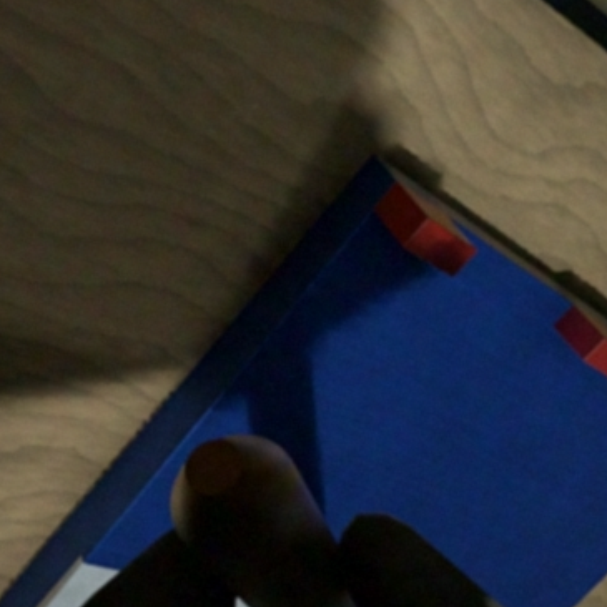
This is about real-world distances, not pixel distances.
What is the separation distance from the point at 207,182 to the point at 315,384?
0.138 ft

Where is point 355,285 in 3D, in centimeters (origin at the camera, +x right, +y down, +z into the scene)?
(0.9, -0.3, 16.3)

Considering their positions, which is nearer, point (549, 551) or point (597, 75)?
point (597, 75)

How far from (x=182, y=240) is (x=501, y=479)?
0.322 feet

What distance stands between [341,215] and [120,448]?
2.38 inches

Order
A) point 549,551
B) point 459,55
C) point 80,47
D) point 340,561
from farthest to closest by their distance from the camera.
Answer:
point 549,551 → point 459,55 → point 80,47 → point 340,561

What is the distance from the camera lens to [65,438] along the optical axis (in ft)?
0.568

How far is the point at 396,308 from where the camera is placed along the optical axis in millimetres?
170

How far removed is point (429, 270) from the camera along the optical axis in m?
0.168

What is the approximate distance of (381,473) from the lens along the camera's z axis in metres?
0.195

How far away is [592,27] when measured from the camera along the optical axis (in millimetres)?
151

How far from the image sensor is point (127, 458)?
177mm

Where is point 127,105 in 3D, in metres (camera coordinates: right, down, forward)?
(-0.025, -0.028, 0.140)

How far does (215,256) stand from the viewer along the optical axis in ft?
0.530

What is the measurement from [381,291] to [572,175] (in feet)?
0.150

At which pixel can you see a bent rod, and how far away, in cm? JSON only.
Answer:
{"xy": [251, 479], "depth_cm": 8.2}

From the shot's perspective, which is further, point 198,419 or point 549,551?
point 549,551

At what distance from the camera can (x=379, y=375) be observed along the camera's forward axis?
178 millimetres
